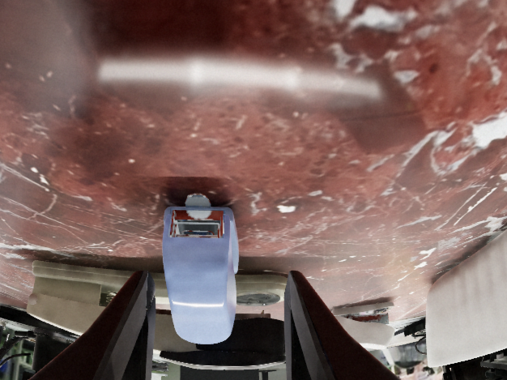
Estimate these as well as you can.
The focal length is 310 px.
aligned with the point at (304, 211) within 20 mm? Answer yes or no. No.
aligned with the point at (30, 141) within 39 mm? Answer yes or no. No.
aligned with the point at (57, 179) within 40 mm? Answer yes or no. No.
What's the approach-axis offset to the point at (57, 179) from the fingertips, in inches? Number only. 0.6
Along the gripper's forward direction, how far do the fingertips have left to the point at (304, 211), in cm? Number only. 2.1
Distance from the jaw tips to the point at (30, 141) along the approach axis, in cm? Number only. 1.0
